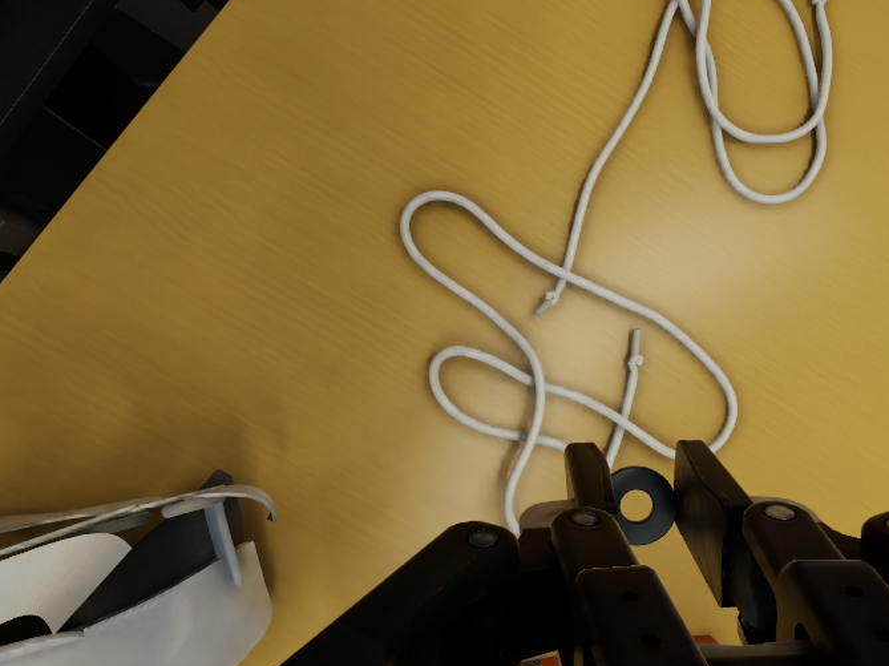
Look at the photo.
my fingertips and the white string at (613, 449): how far apart?
Answer:
29.0 centimeters
my fingertips and the headset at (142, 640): how far apart?
Answer:
28.4 centimeters
